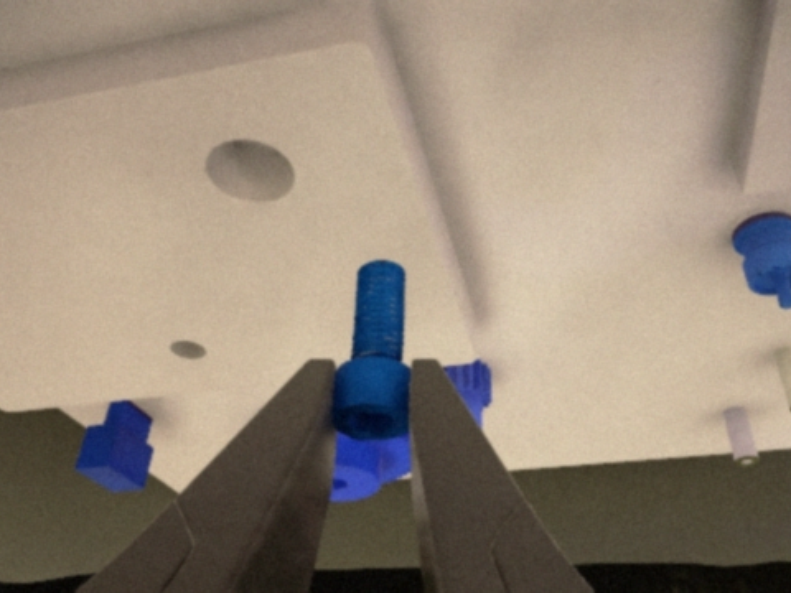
The side offset from the fingertips to the small blue block works out to 9.3 cm left.
From the hand's current position, the small blue stepped cylinder at column 788, row 269 is to the right.
To be level with the small blue stepped cylinder at column 788, row 269, the gripper must still advance 5.1 cm.
